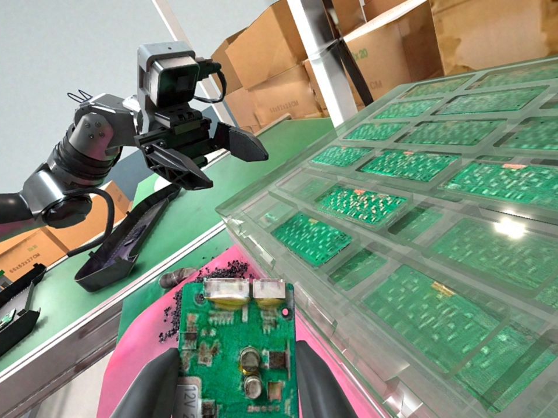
In the depth comparison of the spot at pixel x=164, y=381 and the spot at pixel x=208, y=327, the closer one is the spot at pixel x=164, y=381.
Straight-line distance, the spot at pixel x=210, y=258 to the spot at pixel x=47, y=384: 411 mm.
Looking through the camera, the spot at pixel x=273, y=380 is about 105 mm away.
Looking at the spot at pixel x=39, y=310 and the spot at pixel x=173, y=353, what sits nearer the lens is the spot at pixel x=173, y=353.
From the viewpoint of this photo, the spot at pixel x=210, y=258 is 482 mm away.
Seen from the camera, the spot at pixel x=47, y=384 lies at a depth of 481 mm.
A string stretched from the spot at pixel x=173, y=353 to the spot at pixel x=273, y=380 would measure 40 mm.
The distance of the spot at pixel x=208, y=327 from the spot at pixel x=164, y=381 is about 25 mm.
